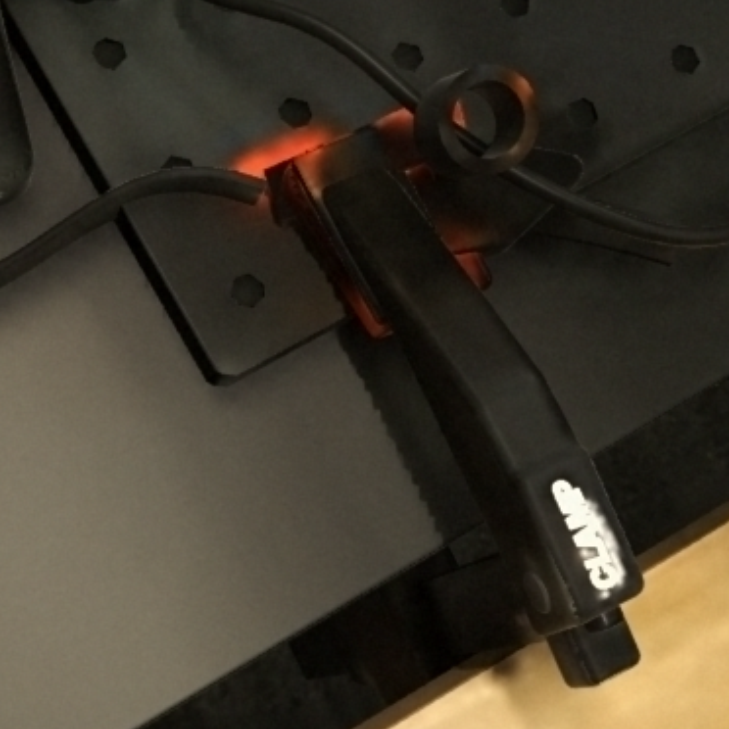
(1) From the camera, how far is the spot at pixel (185,147)? Answer in a sentence.
Solution: The photo places the spot at pixel (185,147) at a depth of 29.1 cm.
(2) Which is farther out, the spot at pixel (234,692) or the spot at pixel (20,471)? Answer in a sentence.
Solution: Ranking the spot at pixel (234,692) and the spot at pixel (20,471) by depth, the farther comes out as the spot at pixel (234,692).
(3) Estimate the distance from the camera to the spot at pixel (628,549). Answer in a sentence.
Solution: The distance from the camera to the spot at pixel (628,549) is 26.3 cm.
(4) How far is the spot at pixel (212,173) from where the picture was taken? Answer in a sentence.
Solution: Along the camera's viewing axis, the spot at pixel (212,173) is 28.1 cm out.
(5) The spot at pixel (234,692) to the spot at pixel (185,147), how far? Answer in a sentence.
Solution: The vector from the spot at pixel (234,692) to the spot at pixel (185,147) has a length of 76.9 cm.
(6) Between the spot at pixel (441,457) and the spot at pixel (20,471), how far is it? Answer in a sentence.
Solution: As the crow flies, the spot at pixel (20,471) to the spot at pixel (441,457) is 7.8 cm.
